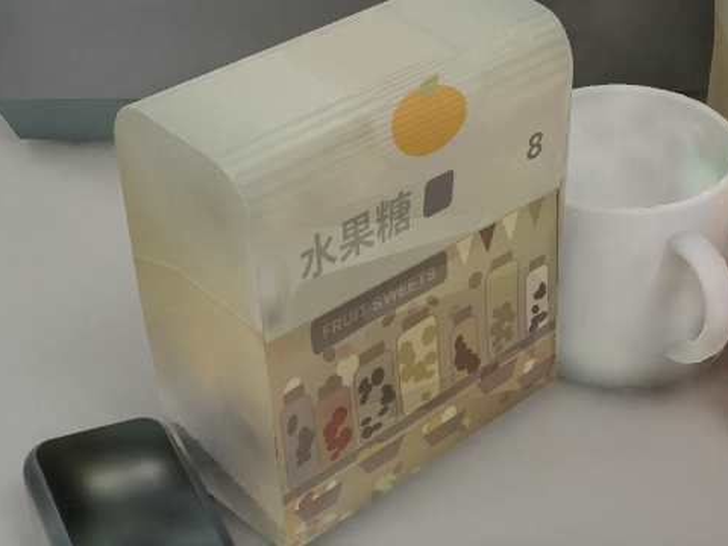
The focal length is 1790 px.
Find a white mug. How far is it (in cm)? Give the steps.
Pixel: (674, 261)
Edges: (644, 388), (658, 88)
Size in the image = √((658 − 644)² + (388 − 88)²) = 300 px
Real size ≈ 8.3 cm
Depth = focal length × real size / size in the image = 1790 × 8.3 / 300 = 49.5 cm
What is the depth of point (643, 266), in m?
0.46
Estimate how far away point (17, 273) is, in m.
0.54
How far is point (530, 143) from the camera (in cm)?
42.8
